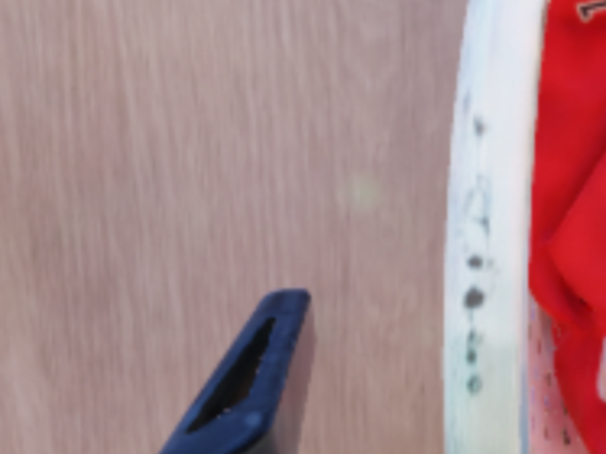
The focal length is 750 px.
In this picture, how far from the camera is pixel (584, 47) (centimetres)? Answer: 19.9 centimeters.
In this picture, how far from the camera is pixel (72, 390) (centimetres)? Answer: 29.3 centimeters.
In this picture, how far from the camera is pixel (510, 111) (centimetres)? Answer: 8.3 centimeters.
In this picture, how far from the camera is pixel (490, 40) (centimetres)? Answer: 8.5 centimeters.
In this picture, how far from the camera is pixel (150, 377) (centimetres)? Answer: 28.7 centimeters.
In this picture, how far from the camera is pixel (17, 400) (centimetres)? Answer: 29.8 centimeters.
What depth would a depth sensor at the camera report for pixel (37, 432) (centimetres)? Answer: 29.9 centimeters.
How far is pixel (17, 400) to pixel (584, 47) (centimetres)? Answer: 23.1 centimeters.
